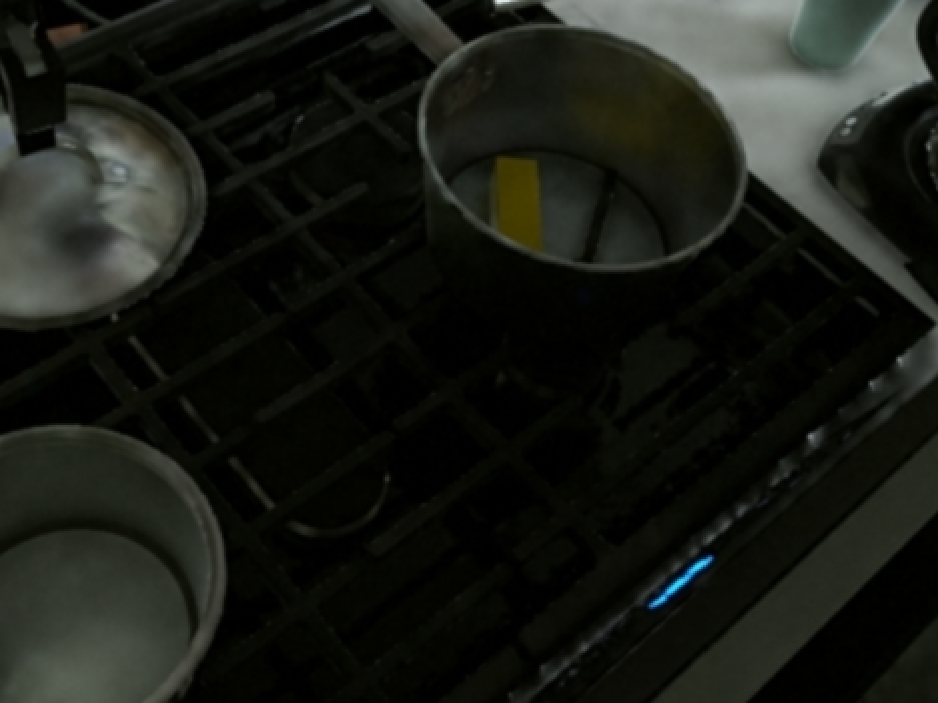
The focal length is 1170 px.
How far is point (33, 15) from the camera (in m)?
0.561
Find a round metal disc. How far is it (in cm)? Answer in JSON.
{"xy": [93, 191], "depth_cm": 71.6}
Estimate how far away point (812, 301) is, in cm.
80.2
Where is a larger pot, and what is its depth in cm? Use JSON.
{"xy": [616, 119], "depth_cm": 76.5}
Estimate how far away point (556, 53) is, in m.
0.740
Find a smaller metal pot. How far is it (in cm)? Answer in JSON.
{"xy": [43, 621], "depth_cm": 57.5}
